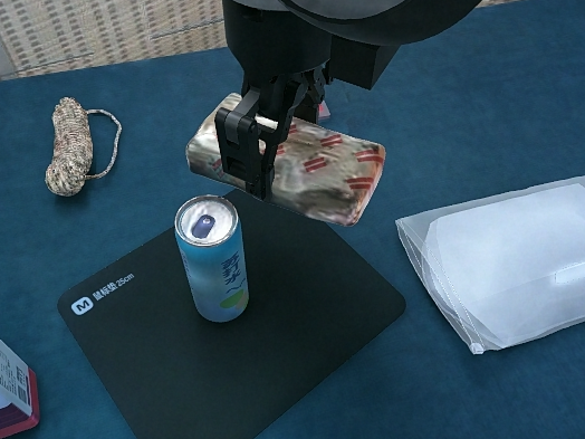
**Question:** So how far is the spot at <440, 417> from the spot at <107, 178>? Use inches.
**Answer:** 18.4 inches.

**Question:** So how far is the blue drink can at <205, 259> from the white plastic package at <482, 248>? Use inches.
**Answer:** 11.2 inches.

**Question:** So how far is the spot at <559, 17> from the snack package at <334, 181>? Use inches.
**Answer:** 27.3 inches.

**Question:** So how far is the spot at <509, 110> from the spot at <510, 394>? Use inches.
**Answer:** 15.9 inches.

